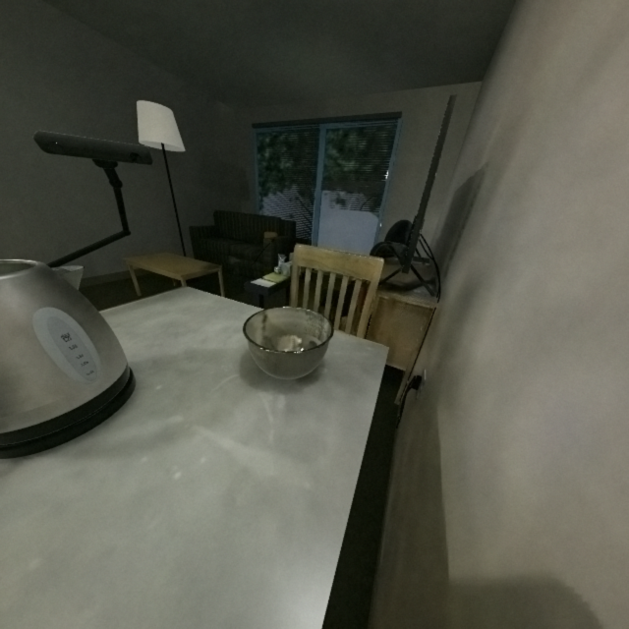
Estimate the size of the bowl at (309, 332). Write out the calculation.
Real size ≈ 13.8 cm
Opposite edges: (247, 343), (329, 343)
Apparent size = 329 − 247 = 82 px
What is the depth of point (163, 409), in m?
0.325
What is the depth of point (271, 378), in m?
0.400
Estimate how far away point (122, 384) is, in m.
0.322
